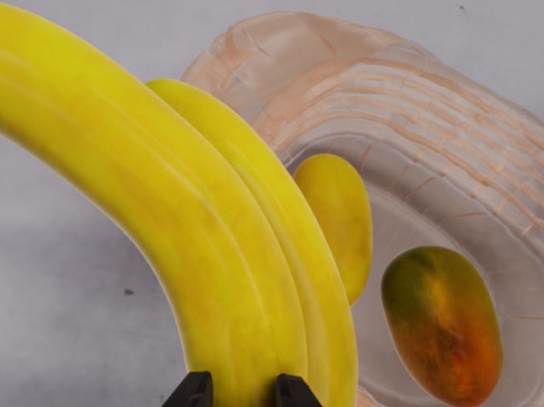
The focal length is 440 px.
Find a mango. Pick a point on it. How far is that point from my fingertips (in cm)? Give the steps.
Where the fingertips would meet: at (244, 368), depth ≈ 10.8 cm
Mango: at (427, 320), depth ≈ 28.5 cm
Forward = object depth − fingertip depth = 28.5 − 10.8 = 17.7 cm
Right of the fingertips ≈ 11.6 cm
Down from the fingertips ≈ 3.5 cm
Distance = √(forward² + right² + down²) = √(17.7² + 11.6² + 3.5²) = 21.4 cm
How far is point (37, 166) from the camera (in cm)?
35.5
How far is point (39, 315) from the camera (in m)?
0.33
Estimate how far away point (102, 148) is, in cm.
11.5
